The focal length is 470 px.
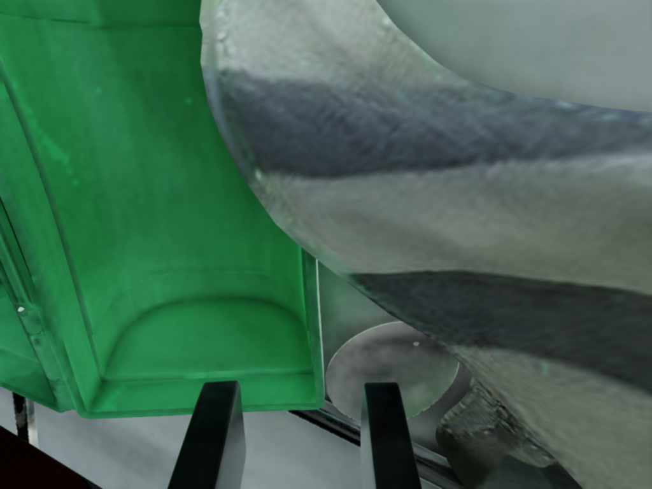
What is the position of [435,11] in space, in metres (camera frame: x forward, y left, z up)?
(0.106, -0.024, 0.052)

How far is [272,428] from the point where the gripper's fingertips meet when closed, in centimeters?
12.8

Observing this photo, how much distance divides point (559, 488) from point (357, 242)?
109 millimetres

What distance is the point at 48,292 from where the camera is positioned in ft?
0.404

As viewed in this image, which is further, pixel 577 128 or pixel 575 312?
pixel 575 312

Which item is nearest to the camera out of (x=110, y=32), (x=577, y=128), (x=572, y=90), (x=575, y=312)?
(x=577, y=128)

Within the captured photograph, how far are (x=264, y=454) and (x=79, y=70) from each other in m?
0.186

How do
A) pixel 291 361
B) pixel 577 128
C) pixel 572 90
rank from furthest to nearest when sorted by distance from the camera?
pixel 291 361
pixel 572 90
pixel 577 128

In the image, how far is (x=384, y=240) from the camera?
87 millimetres

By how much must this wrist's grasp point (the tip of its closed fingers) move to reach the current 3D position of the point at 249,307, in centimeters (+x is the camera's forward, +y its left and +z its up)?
(6.9, 2.3, 1.4)

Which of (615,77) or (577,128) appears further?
(615,77)

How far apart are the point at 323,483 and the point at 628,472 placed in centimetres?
16.5

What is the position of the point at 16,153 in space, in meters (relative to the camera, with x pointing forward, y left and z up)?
(0.110, 0.072, 0.021)

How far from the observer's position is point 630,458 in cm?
8.4

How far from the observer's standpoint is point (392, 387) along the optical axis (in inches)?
3.64

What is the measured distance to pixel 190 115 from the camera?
135 mm

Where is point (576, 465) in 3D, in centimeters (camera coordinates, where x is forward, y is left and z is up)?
(9.1, -4.9, -4.3)

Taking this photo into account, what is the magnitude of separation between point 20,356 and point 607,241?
0.597 ft

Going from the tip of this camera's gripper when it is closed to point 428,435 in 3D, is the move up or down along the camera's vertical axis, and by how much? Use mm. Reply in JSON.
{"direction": "down", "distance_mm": 35}

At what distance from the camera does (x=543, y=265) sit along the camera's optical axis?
75mm

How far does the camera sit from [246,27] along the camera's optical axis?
2.95 inches

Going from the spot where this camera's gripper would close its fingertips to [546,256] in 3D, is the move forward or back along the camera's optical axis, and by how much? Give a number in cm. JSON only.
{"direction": "back", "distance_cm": 2.7}

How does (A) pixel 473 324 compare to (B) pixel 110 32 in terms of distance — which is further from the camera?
(B) pixel 110 32

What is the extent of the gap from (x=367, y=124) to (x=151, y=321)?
4.91 inches

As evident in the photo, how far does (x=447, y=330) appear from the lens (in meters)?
0.098

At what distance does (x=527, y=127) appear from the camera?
0.200ft
